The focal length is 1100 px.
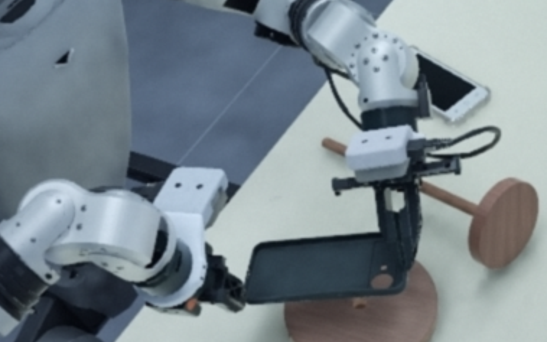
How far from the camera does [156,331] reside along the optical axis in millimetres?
1067

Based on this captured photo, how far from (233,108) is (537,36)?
1230 millimetres

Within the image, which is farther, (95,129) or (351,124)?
(351,124)

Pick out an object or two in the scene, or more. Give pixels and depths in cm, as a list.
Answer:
- black phone case (349, 266): 98.3 cm
- wooden stand (511, 231): 102.9 cm

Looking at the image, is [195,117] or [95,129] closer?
[95,129]

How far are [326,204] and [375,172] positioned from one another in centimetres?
25.3

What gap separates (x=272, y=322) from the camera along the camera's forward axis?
1051 mm

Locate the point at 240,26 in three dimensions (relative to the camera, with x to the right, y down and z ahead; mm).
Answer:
(-79, -343, 2619)

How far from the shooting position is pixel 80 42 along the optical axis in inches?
38.39

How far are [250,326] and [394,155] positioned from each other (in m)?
0.265

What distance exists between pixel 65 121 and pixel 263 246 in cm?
21.6

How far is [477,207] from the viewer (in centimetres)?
104.7

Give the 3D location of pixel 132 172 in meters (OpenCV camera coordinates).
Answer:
(-0.281, 0.003, 2.180)

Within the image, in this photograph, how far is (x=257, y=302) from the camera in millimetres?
976

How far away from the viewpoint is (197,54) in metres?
2.577

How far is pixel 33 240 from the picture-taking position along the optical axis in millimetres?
793

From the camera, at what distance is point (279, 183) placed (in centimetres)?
117.3

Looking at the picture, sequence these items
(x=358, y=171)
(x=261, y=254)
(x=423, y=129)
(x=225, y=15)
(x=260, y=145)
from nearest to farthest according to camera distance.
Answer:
(x=358, y=171) → (x=261, y=254) → (x=423, y=129) → (x=260, y=145) → (x=225, y=15)
